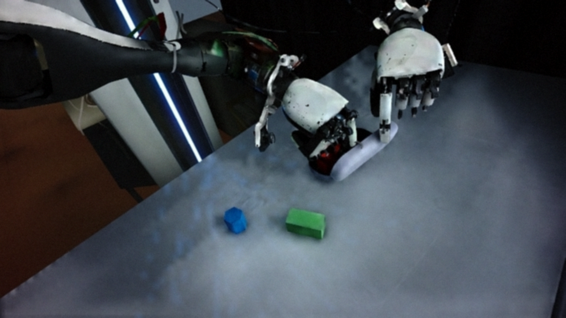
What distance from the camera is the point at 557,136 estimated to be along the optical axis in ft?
1.59

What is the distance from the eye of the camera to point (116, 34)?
1.023 ft

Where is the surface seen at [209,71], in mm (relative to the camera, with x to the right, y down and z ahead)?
(-116, -139, 396)

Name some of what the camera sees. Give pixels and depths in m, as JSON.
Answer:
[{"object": "small blue block", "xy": [239, 223], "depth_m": 0.415}, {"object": "green rectangular block", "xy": [312, 221], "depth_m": 0.395}]

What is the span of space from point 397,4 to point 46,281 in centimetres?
72.2

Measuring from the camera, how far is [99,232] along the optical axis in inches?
18.65

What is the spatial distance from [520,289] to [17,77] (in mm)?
622

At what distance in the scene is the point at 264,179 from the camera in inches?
20.19

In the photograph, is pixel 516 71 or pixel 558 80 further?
pixel 516 71

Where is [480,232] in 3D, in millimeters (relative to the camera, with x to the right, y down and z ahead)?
(297, 111, 374)

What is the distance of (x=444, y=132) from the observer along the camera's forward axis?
53.6cm

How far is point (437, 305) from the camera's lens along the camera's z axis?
12.51 inches

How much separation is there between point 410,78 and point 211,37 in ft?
1.03

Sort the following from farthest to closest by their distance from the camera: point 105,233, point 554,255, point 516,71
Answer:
point 516,71, point 105,233, point 554,255

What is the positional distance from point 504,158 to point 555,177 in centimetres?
7.2

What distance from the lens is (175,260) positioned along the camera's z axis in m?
0.41

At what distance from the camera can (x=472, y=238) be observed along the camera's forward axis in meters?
0.37
